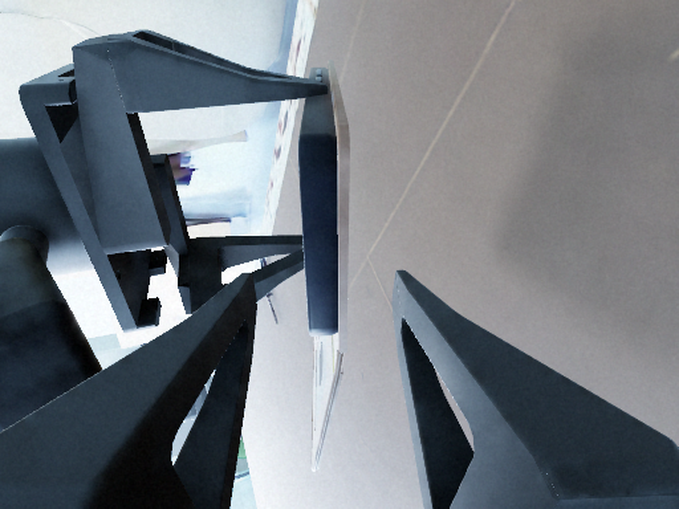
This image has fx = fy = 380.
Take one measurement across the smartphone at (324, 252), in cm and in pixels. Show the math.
True span ≈ 18.9 cm
Edge pixels: (324, 67), (324, 449)
Span in pixels = 449 − 67 = 382 px
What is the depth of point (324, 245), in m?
0.120
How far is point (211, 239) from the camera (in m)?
0.217
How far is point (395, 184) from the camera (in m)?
0.519
